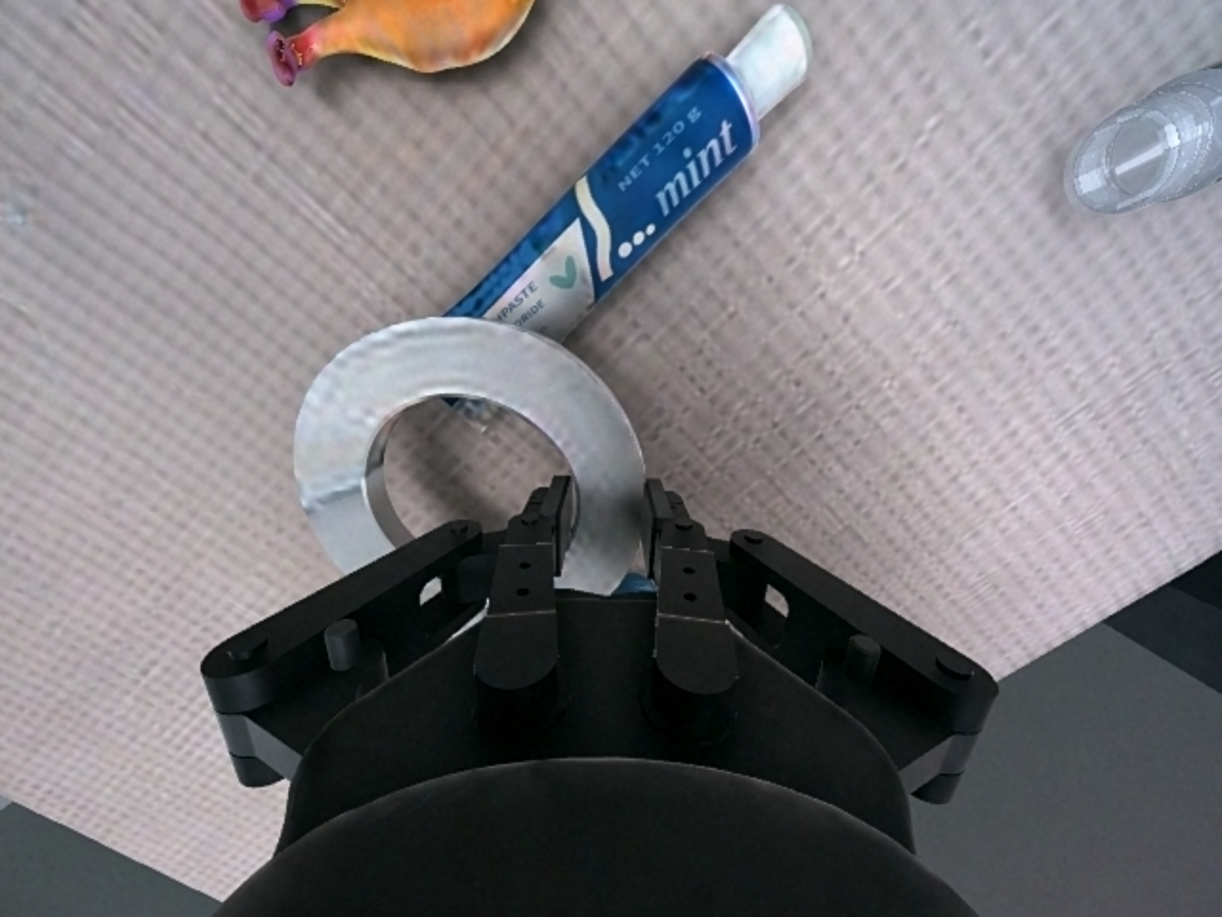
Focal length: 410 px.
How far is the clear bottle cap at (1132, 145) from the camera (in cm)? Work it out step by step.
True size ≈ 3.6 cm
Edge pixels: (1115, 109), (1160, 200)
Apparent size = √((1160 - 1115)² + (200 - 109)²) = 102 px
Distance from the camera = focal length · true size / apparent size = 410 · 3.6 / 102 = 14.5 cm
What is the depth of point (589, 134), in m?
0.171
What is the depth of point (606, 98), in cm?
16.8
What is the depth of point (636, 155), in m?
0.146
